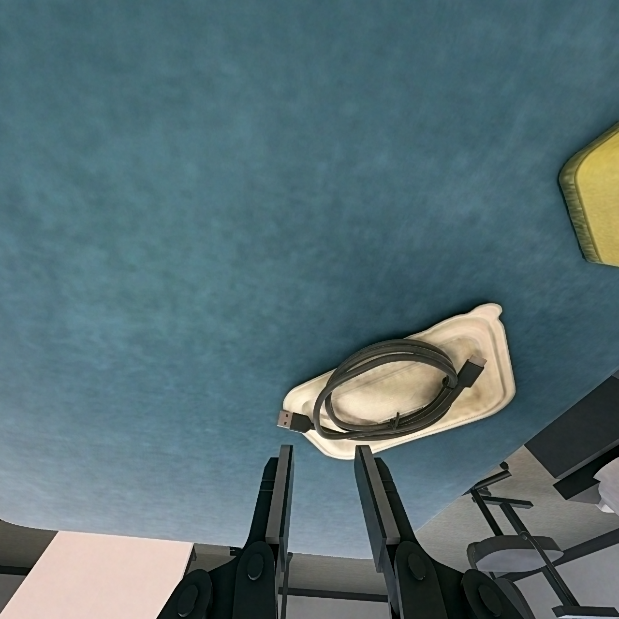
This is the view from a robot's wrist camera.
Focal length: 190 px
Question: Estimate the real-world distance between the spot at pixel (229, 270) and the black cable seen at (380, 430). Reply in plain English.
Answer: The black cable seen at (380, 430) lies at a distance from the spot at pixel (229, 270) of about 19.2cm.

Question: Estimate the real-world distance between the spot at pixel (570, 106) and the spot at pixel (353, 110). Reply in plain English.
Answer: The spot at pixel (353, 110) lies at a distance from the spot at pixel (570, 106) of about 10.1cm.

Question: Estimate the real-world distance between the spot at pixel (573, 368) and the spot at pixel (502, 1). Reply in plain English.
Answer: The spot at pixel (502, 1) lies at a distance from the spot at pixel (573, 368) of about 23.7cm.

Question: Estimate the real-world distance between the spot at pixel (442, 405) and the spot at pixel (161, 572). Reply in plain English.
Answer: The spot at pixel (161, 572) lies at a distance from the spot at pixel (442, 405) of about 167.0cm.

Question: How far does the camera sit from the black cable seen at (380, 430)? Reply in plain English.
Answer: The picture puts the black cable seen at (380, 430) at a depth of 17.8cm.

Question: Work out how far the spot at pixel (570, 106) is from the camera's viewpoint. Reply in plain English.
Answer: The depth of the spot at pixel (570, 106) is 8.7cm.

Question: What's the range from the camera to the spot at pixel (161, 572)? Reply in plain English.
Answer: The picture puts the spot at pixel (161, 572) at a depth of 92.3cm.

